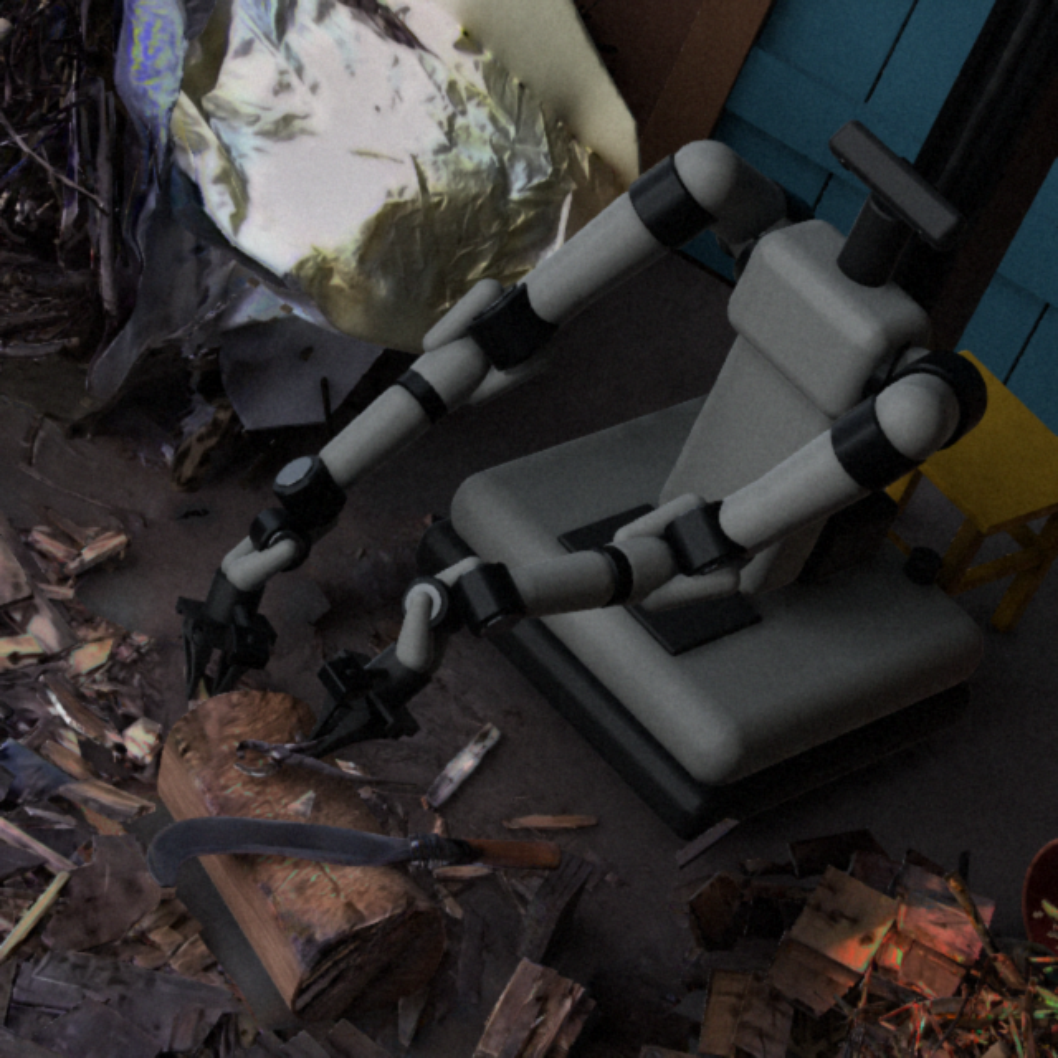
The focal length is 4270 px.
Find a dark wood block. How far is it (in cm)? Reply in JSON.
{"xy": [705, 919], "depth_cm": 453.6}
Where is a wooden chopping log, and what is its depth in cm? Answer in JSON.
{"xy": [377, 956], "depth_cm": 430.8}
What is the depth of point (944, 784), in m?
4.96
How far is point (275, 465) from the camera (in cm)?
496.7
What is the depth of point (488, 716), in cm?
478.6
